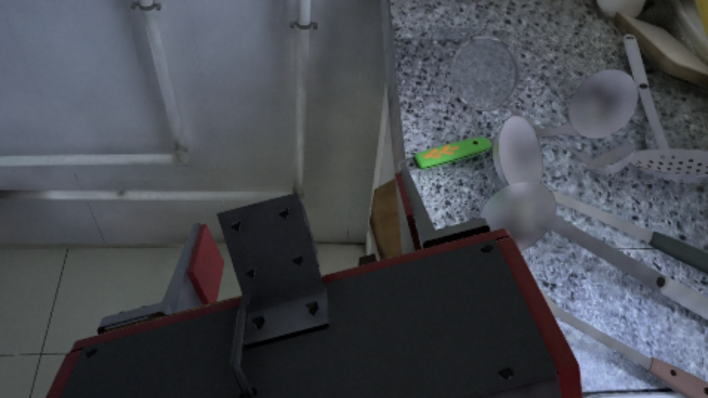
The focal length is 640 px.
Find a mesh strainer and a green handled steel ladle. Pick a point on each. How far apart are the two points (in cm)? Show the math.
Mesh strainer: at (481, 63), depth ≈ 85.3 cm
Green handled steel ladle: at (603, 97), depth ≈ 85.6 cm
Gap across the image ≈ 16.8 cm
Depth gap = 85.6 - 85.3 = 0.3 cm
Straight-line distance = √(gap across the image² + depth gap²) = √(16.8² + 0.3²) = 16.8 cm
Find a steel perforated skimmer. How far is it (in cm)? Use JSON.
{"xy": [680, 155], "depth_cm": 84.7}
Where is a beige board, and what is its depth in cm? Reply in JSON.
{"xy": [659, 46], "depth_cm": 94.7}
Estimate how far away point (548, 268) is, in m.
0.717
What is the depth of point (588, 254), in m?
0.737
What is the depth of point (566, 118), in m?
0.869
